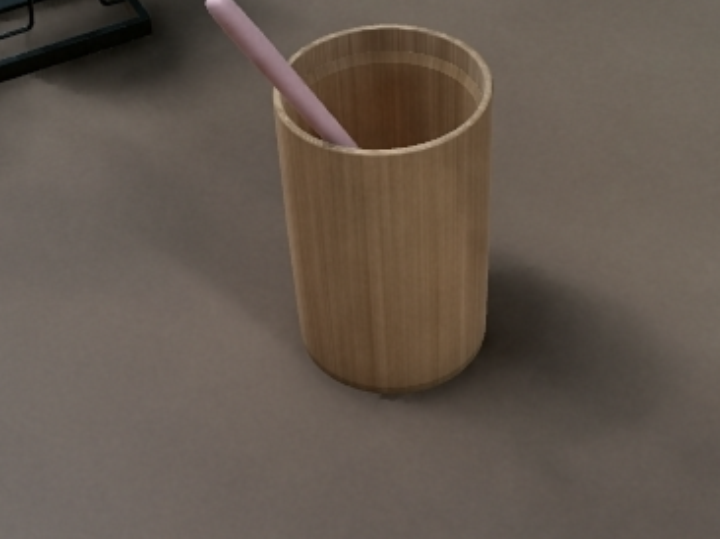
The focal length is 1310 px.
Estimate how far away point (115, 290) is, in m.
0.593
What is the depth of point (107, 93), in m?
0.710
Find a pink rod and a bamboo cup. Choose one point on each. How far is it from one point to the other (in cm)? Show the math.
Pink rod: pixel (317, 115), depth ≈ 44.2 cm
Bamboo cup: pixel (366, 286), depth ≈ 49.1 cm
Difference across the image ≈ 6.5 cm
Depth difference = 49.1 - 44.2 = 4.9 cm
Distance = sqrt(difference across the image^2 + depth difference^2) = sqrt(6.5^2 + 4.9^2) = 8.1 cm
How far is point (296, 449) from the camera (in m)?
0.515
